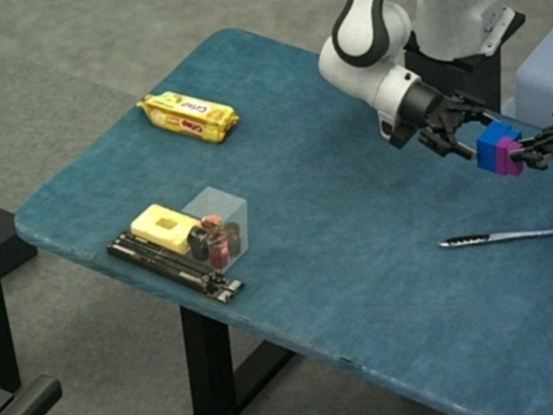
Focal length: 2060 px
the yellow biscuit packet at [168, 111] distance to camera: 392 centimetres
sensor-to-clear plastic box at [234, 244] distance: 361 centimetres
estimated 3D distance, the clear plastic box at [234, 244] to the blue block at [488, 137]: 48 centimetres
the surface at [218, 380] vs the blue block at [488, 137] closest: the blue block at [488, 137]
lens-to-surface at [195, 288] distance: 358 centimetres
